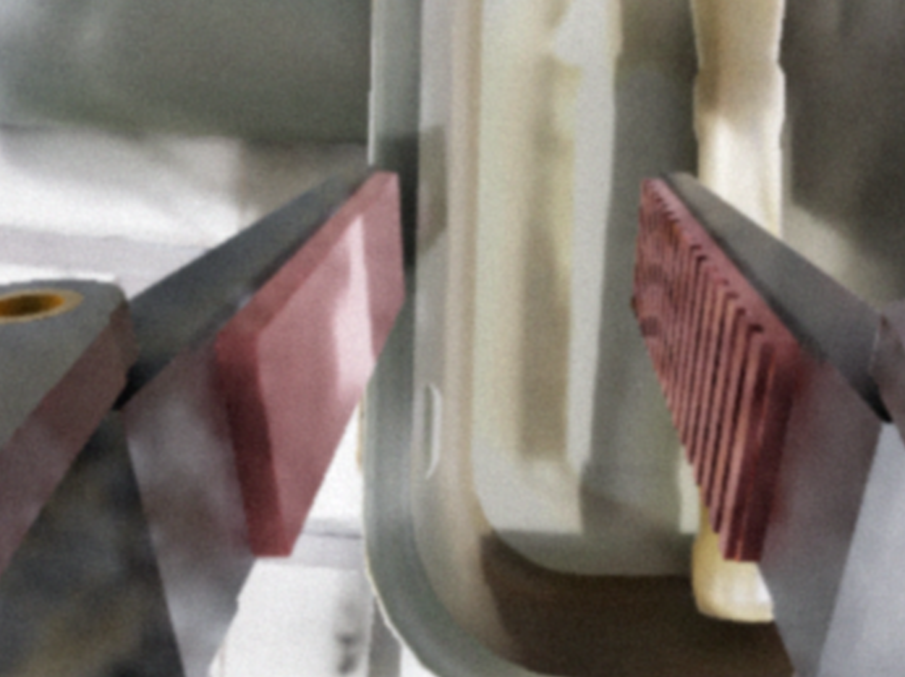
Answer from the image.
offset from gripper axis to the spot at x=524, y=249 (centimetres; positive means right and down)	[0.0, 2.4]
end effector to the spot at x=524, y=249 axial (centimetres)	8.2
